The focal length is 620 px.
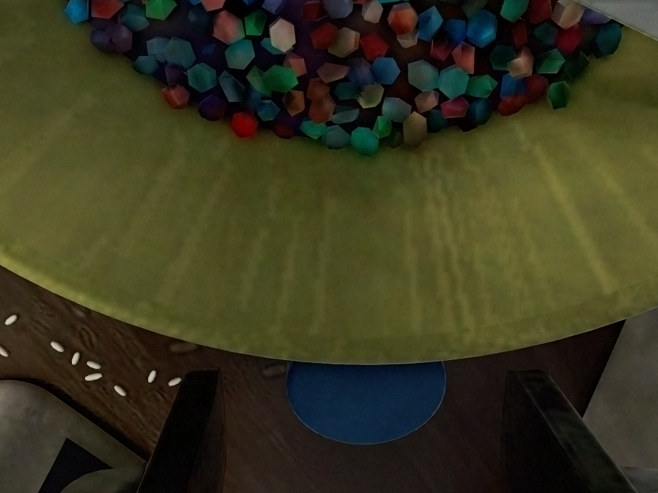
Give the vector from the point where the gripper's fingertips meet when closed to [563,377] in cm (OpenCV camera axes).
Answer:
(6.5, 1.0, 6.9)

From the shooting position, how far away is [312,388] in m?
0.11

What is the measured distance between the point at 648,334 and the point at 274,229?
113mm

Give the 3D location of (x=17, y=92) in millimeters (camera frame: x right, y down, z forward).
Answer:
(-51, -25, 100)

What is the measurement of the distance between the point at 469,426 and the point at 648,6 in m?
0.15

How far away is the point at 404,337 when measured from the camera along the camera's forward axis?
0.10 m

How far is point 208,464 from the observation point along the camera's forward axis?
0.313 feet

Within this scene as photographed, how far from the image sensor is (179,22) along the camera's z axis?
0.11 m

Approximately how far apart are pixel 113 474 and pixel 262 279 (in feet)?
0.12

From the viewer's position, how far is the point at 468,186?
0.12m

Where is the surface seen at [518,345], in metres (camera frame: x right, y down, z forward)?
(0.030, 0.015, 0.097)

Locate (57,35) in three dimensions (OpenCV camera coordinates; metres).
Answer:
(-0.048, -0.038, 0.109)

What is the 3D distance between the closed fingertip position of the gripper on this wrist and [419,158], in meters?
0.05

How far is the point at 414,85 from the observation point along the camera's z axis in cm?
11.8

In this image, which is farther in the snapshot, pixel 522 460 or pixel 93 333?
pixel 93 333

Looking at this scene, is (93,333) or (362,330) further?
(93,333)

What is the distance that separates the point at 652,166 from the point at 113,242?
0.09 meters

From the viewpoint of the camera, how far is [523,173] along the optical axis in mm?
114

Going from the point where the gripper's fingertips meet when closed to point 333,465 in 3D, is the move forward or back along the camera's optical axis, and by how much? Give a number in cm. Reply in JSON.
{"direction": "forward", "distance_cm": 8.8}

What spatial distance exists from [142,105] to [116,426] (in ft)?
0.41

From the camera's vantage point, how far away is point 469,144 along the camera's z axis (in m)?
0.12

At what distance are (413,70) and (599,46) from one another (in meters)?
0.03

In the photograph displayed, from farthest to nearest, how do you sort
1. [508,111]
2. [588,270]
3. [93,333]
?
1. [93,333]
2. [508,111]
3. [588,270]

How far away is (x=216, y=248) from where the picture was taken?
106mm

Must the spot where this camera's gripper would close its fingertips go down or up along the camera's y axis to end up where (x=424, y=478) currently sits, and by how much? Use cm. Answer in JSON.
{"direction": "down", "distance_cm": 5.0}

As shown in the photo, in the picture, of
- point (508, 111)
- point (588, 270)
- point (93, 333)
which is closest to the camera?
point (588, 270)

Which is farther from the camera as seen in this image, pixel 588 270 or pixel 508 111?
pixel 508 111
